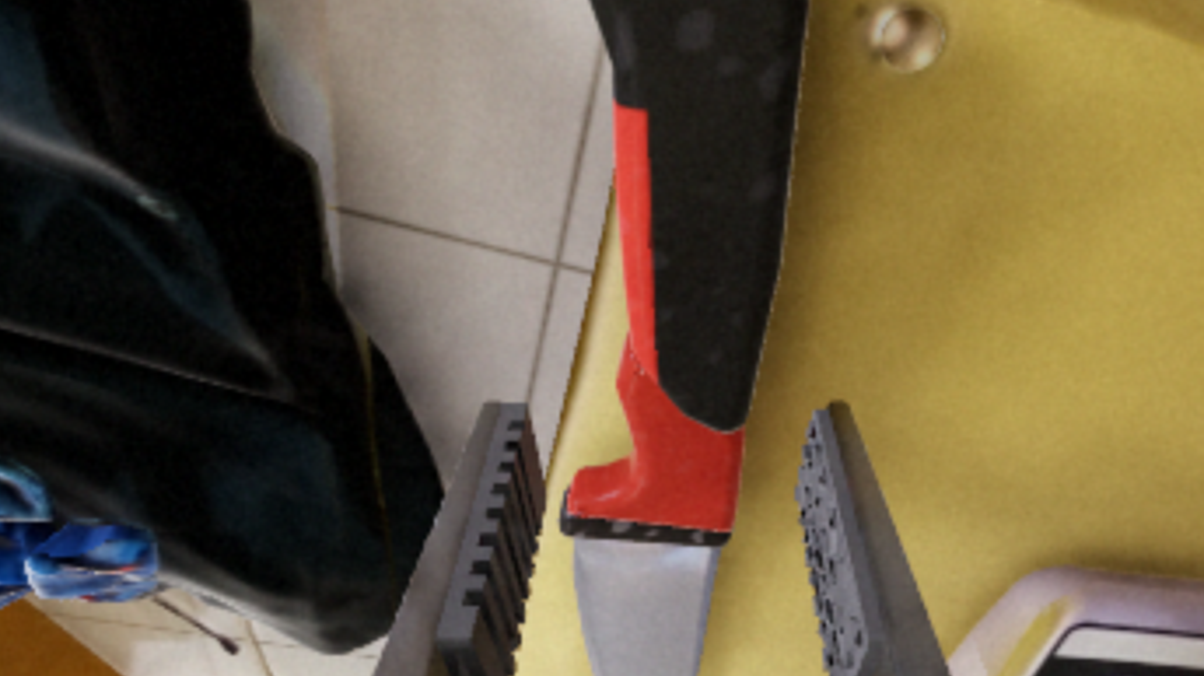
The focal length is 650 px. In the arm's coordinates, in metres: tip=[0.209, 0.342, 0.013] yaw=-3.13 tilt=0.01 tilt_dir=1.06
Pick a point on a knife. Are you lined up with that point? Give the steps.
Knife: pixel (715, 236)
Where the gripper would land: (667, 394)
Error right in the picture ≈ 0.007 m
Error up in the picture ≈ 0.035 m
Picture right, in the arm's axes = (cos(yaw), sin(yaw)) = (cos(-3.13), sin(-3.13)) = (-1.000, -0.012)
Picture up, in the arm's axes = (-sin(yaw), cos(yaw)) = (0.012, -1.000)
Move = error right · picture right + error up · picture up = 0.007 · (-1.000, -0.012) + 0.035 · (0.012, -1.000) = (-0.007, -0.035) m
Target = tip + move = (0.209, 0.342) + (-0.007, -0.035) = (0.202, 0.307) m
Distance to move = √((-0.007)² + (-0.035)²) = 0.036 m
Lined up (within 0.02 m)? 0.036 ≥ 0.02, so no
